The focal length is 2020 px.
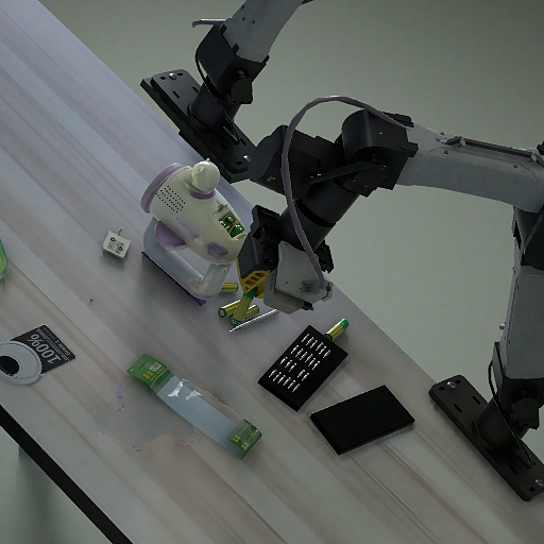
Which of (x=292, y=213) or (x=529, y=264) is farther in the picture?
(x=529, y=264)

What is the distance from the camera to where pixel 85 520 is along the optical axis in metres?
3.251

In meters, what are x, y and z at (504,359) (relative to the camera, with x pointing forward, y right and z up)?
(2.525, 0.290, -0.110)

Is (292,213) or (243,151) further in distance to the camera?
(243,151)

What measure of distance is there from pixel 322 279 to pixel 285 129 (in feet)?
0.573

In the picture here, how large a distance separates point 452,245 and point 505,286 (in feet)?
0.456

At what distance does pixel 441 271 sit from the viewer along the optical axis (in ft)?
13.582

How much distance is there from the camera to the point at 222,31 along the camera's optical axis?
276.7 cm

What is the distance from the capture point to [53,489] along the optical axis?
326.9cm

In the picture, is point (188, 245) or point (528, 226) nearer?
point (528, 226)

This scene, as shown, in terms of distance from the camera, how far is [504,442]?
2.603 metres

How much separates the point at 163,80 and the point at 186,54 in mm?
1430

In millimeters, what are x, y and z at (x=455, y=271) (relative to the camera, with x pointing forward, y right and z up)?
(4160, 378, 1)

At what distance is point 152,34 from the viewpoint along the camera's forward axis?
4.305 meters

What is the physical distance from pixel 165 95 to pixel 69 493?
0.769 metres

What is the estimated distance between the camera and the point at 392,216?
420.5cm

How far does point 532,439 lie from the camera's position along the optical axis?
3.879 meters
